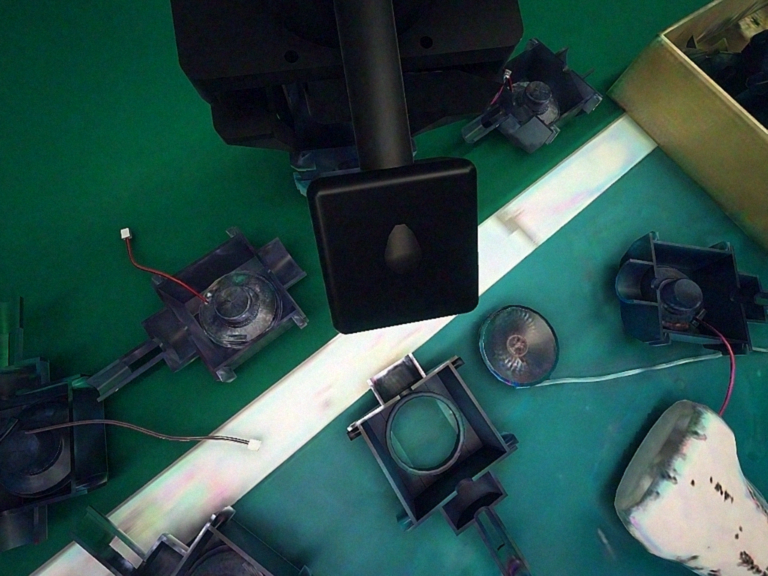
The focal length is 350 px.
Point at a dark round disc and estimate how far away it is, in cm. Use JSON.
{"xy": [523, 344], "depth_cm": 20.8}
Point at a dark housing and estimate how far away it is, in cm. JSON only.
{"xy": [225, 548], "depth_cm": 17.5}
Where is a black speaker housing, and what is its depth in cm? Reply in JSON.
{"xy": [216, 310], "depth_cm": 19.5}
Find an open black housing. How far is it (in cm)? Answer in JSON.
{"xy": [654, 292], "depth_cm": 21.1}
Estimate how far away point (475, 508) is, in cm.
17.5
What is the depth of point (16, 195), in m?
0.231
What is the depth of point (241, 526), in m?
0.182
